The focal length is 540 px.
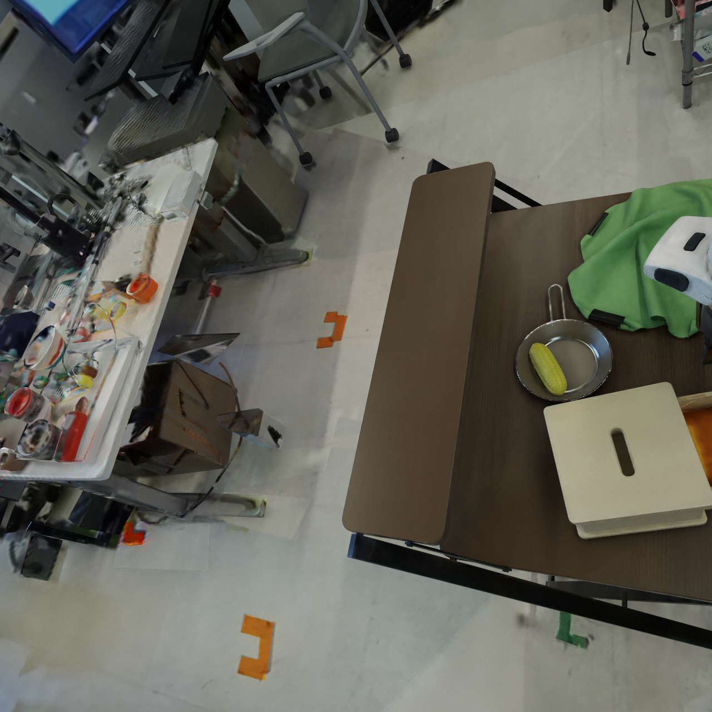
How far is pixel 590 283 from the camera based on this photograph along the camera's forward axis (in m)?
0.854

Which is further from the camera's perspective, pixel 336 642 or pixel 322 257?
pixel 322 257

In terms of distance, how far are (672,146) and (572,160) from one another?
0.304 m

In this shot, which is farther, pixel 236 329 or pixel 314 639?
pixel 236 329

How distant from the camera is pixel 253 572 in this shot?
5.638 ft

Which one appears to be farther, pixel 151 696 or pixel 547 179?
pixel 547 179

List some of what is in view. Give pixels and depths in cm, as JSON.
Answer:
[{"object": "yellow corn", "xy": [559, 384], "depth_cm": 78.8}, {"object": "wooden box", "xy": [618, 475], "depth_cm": 62.3}]

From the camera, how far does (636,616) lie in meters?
0.902

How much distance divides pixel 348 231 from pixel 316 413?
0.820 metres

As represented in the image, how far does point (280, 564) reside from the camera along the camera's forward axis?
5.535 ft

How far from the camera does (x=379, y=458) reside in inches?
29.78

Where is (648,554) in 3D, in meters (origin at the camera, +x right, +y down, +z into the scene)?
(0.364, 0.246, 0.669)

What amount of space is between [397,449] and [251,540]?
3.948ft

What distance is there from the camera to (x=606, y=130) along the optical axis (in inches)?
74.37

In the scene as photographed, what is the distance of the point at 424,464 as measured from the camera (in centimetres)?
72.0

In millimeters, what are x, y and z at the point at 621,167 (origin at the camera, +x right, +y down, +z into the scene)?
(882, -627, 1789)

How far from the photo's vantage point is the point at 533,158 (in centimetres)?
198.3

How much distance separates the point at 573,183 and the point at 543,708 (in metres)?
1.557
